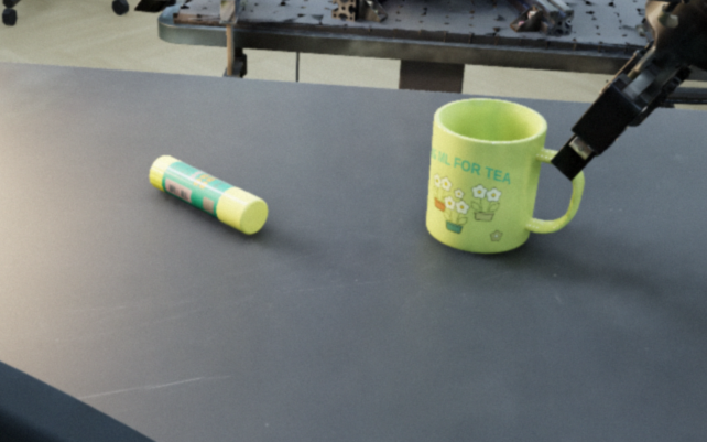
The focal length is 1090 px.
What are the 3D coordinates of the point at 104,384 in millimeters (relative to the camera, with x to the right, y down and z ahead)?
(-160, 105, 690)

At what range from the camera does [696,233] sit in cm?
90.7

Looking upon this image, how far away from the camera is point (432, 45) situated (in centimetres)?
130.7

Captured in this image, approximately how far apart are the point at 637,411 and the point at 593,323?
0.10 meters

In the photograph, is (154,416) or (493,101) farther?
(493,101)

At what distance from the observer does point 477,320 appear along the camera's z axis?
77.8 cm

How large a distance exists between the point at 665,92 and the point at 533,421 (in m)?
0.24

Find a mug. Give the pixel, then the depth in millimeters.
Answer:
(479, 132), 896 millimeters

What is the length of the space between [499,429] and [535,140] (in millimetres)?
246

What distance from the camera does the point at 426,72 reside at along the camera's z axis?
1395mm

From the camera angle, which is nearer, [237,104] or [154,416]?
[154,416]

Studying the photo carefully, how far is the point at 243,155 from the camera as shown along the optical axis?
1.00 m

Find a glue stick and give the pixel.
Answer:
(192, 182)

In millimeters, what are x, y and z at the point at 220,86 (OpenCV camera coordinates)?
(-140, -142, 1143)

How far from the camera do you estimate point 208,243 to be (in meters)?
0.85

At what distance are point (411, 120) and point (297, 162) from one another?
151mm

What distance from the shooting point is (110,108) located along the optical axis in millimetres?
1079

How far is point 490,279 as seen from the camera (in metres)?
0.83

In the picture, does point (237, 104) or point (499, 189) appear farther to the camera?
point (237, 104)
